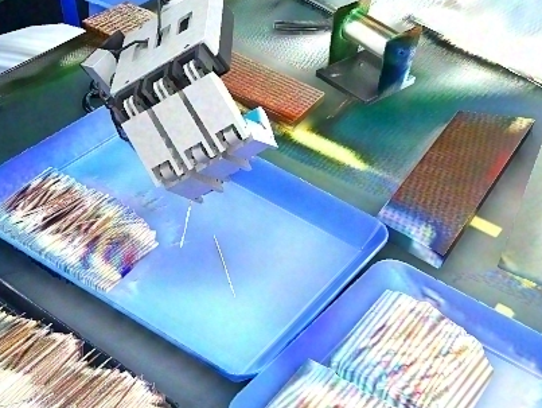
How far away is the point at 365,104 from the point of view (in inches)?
48.40

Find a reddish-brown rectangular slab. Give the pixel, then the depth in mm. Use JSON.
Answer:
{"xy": [441, 209], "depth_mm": 1057}

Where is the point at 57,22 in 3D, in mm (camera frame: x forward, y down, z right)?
(2775, -506, -595)

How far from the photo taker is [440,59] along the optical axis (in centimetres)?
135.3

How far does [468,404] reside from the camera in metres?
0.860

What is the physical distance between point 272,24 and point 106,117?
35.4cm

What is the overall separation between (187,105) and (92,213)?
0.676 feet

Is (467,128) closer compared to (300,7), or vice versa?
(467,128)

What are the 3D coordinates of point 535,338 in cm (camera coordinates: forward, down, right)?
(91.0, 12.6, 24.7)

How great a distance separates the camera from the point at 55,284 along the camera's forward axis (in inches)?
36.32

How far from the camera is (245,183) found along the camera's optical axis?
1.068 m

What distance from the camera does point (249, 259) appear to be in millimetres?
980

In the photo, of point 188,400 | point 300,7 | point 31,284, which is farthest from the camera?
point 300,7

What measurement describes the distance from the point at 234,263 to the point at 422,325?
0.195 m

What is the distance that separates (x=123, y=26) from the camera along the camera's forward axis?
127.8cm

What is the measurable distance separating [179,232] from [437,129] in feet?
1.272

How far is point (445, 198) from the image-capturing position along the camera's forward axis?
107.3cm

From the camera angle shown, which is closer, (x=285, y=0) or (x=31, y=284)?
(x=31, y=284)
